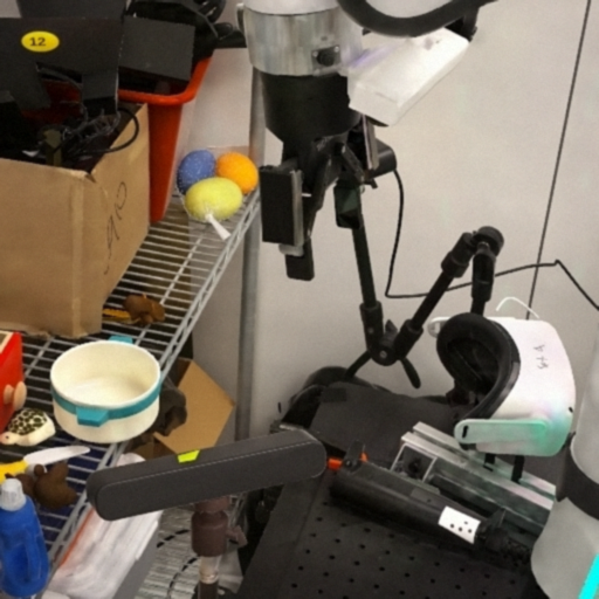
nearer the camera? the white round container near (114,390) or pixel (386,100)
It looks like pixel (386,100) is nearer.

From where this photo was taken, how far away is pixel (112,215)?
It's 1.82 m away.

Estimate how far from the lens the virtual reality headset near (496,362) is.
Looks like 1.54 m.

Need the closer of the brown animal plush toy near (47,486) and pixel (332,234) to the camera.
The brown animal plush toy near (47,486) is the nearer one.

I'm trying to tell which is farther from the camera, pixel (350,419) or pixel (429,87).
That's pixel (350,419).

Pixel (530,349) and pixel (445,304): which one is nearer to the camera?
Pixel (530,349), it seems.

